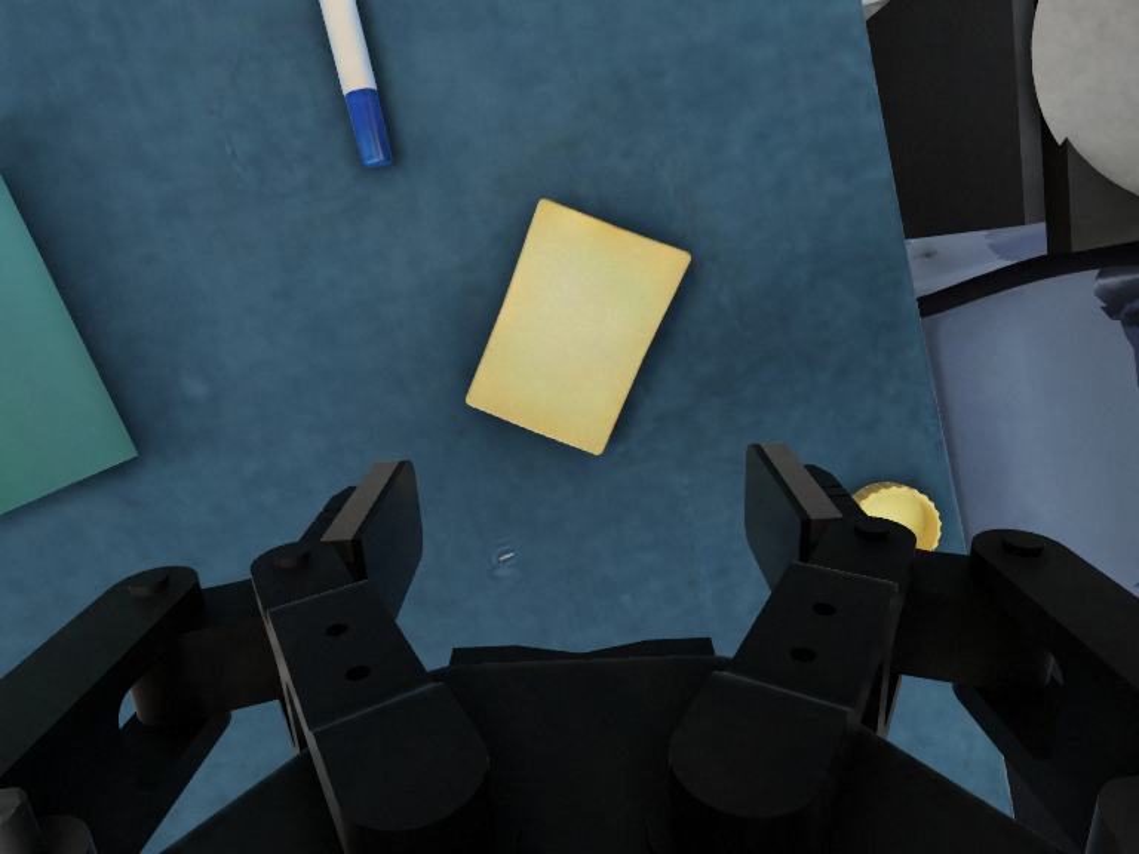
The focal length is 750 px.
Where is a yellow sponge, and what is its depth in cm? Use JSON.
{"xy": [625, 289], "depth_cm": 33.0}
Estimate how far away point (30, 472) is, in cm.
29.3
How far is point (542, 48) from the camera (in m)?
0.34
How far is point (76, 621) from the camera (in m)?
0.10
